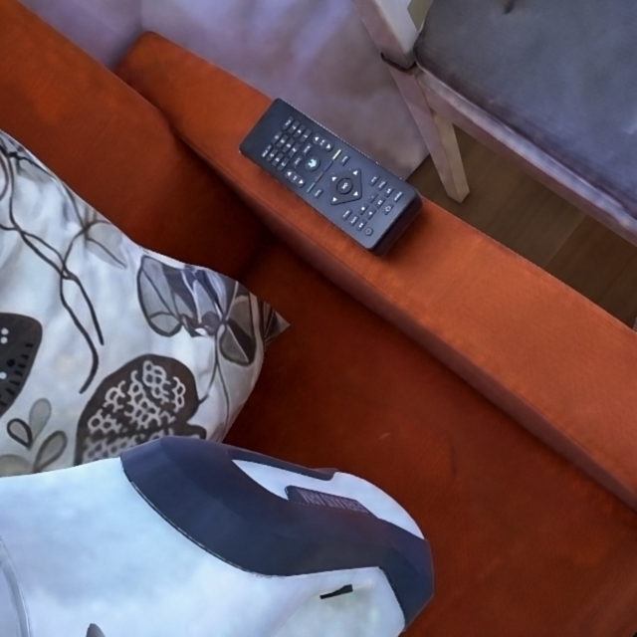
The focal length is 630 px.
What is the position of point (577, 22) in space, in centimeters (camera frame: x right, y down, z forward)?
(26.0, -29.7, 63.2)

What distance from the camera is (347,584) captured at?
25.9 centimetres

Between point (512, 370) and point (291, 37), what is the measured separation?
0.591m

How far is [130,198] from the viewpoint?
604 millimetres

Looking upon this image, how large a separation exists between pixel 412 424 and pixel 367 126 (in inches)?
22.78

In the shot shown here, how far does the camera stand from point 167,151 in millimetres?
608

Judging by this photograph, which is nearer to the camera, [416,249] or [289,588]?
[289,588]

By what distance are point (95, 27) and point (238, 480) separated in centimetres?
61.7

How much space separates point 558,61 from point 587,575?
1.600 feet

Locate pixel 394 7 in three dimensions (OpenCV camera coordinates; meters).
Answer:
(0.080, -0.325, 0.659)

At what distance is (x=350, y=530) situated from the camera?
0.244 meters

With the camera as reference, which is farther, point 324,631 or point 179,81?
point 179,81

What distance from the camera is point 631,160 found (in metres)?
0.586

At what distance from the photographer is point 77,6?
632mm

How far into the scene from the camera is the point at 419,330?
514 mm

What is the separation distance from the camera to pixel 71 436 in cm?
43.7

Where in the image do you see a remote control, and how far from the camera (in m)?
[361, 182], 0.460 m

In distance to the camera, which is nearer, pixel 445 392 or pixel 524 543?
pixel 524 543
